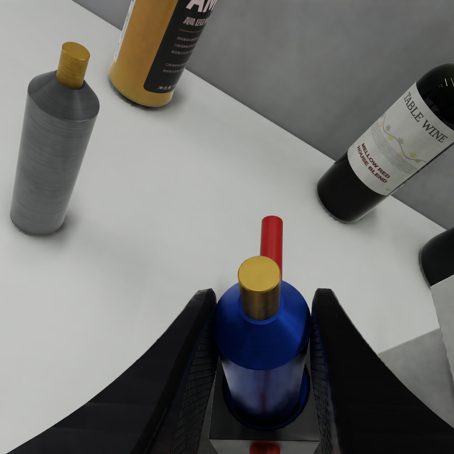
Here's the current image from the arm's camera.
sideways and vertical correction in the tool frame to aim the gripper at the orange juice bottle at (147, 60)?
Left 94 mm, up 55 mm.
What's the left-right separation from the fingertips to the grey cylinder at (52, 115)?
Left 89 mm.
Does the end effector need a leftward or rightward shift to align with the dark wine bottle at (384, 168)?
Right.
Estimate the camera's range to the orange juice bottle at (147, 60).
Around 300 mm.
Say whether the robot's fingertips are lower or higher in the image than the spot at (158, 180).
Lower.
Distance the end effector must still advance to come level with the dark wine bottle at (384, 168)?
Around 235 mm.
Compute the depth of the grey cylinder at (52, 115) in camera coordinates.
Around 165 mm.
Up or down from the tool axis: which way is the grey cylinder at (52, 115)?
Up.
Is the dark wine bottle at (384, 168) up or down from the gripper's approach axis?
Down.
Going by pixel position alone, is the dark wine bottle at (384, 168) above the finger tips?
Yes.
